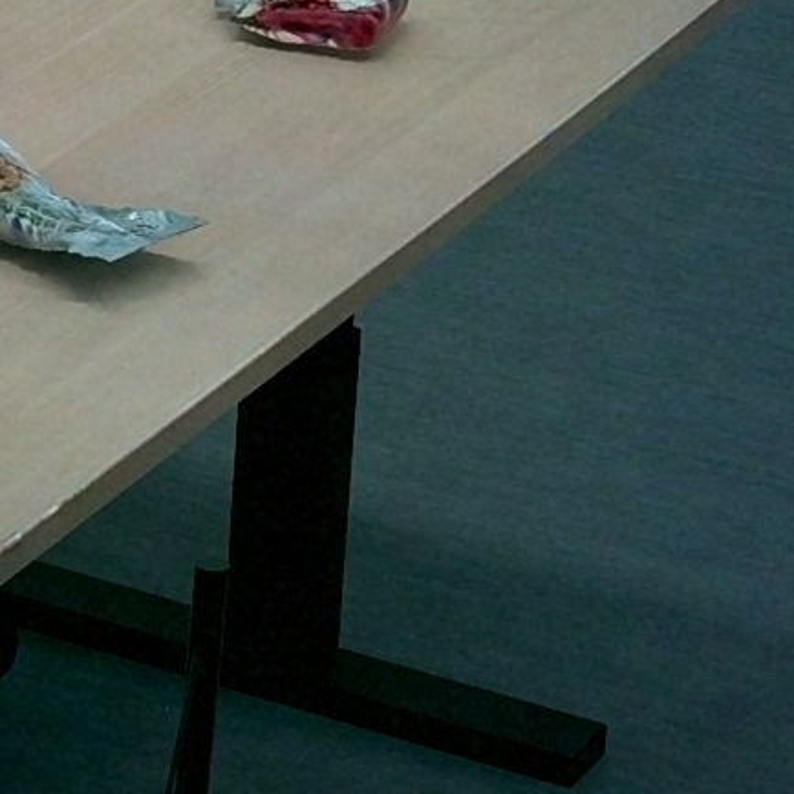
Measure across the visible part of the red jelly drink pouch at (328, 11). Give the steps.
True size ~ 12.4 cm
Edges: (236, 11), (404, 11)
Apparent size = 404 - 236 = 168 px
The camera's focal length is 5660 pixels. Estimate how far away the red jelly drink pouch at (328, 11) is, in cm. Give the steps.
Distance = focal length * true size / apparent size = 5660 * 12.4 / 168 = 417.8 cm
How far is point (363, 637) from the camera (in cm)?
475.5
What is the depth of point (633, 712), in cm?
465.6
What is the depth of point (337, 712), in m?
4.611
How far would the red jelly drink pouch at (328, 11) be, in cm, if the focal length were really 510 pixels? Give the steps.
Distance = focal length * true size / apparent size = 510 * 12.4 / 168 = 37.6 cm
